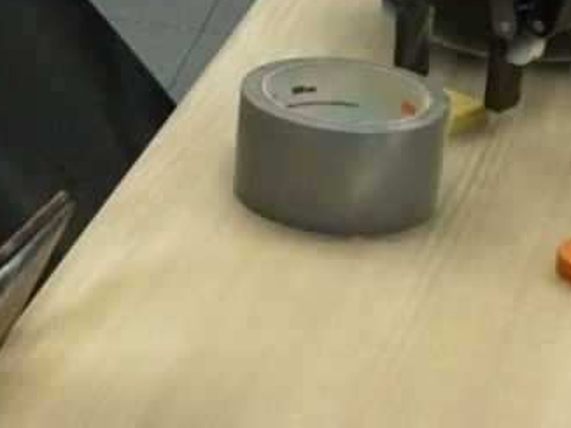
To grasp the grey tape roll at (291, 132), the gripper must open about 0.09 m.
